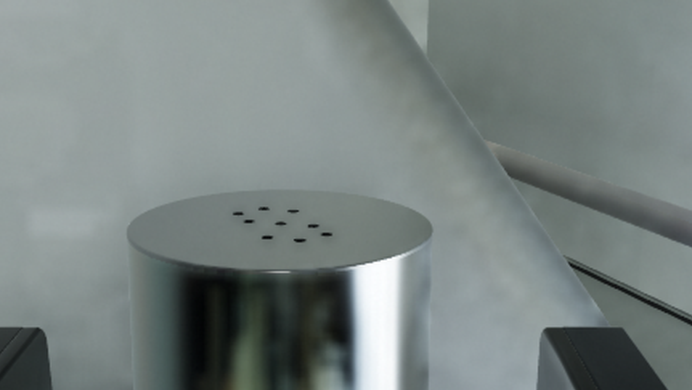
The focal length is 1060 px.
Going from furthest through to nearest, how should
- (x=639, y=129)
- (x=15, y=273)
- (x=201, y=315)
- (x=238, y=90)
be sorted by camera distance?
(x=639, y=129)
(x=238, y=90)
(x=15, y=273)
(x=201, y=315)

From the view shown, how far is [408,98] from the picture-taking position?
0.671ft

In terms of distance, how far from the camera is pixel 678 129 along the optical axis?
1.335 feet

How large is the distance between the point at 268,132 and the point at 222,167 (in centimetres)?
1.1

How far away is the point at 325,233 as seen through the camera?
10.8 centimetres

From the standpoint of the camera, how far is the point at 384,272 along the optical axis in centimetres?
10.0

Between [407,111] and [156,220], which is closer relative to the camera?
[156,220]

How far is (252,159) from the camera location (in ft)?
0.62

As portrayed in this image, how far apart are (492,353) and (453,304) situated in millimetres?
12

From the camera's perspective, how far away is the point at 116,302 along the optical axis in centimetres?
17.3

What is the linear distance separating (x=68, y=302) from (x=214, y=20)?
5.7 centimetres

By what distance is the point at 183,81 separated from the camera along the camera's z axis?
0.19m

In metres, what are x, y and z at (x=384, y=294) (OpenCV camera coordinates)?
(0.004, 0.009, 0.101)

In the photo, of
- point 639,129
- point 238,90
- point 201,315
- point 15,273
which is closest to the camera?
point 201,315

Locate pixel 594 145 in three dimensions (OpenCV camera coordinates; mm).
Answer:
(107, -21, 457)

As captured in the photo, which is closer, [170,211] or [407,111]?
[170,211]

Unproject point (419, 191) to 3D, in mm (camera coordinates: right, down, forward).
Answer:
(14, -1, 198)

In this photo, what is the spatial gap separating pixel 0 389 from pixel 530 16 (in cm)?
43.9

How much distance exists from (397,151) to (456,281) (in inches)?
1.04

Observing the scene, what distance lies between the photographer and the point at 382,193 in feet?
0.64

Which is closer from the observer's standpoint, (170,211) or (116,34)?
(170,211)

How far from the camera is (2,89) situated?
17.6cm
